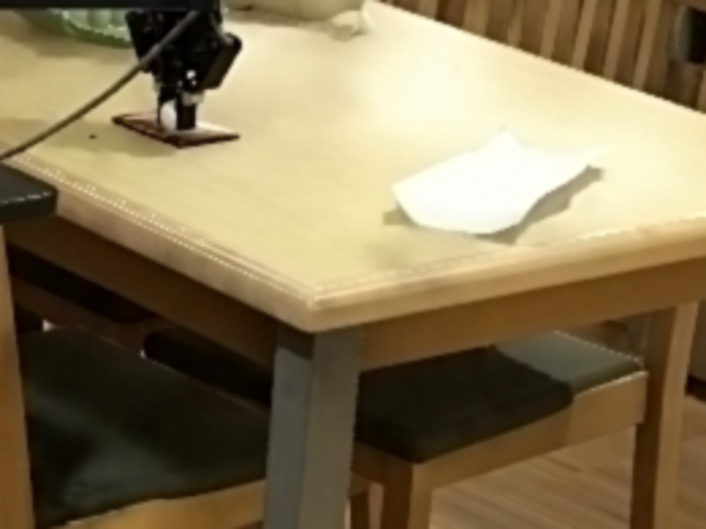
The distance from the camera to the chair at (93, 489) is 2.80m.
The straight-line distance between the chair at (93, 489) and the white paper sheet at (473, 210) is 0.46m.
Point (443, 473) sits 3.09m from the camera.
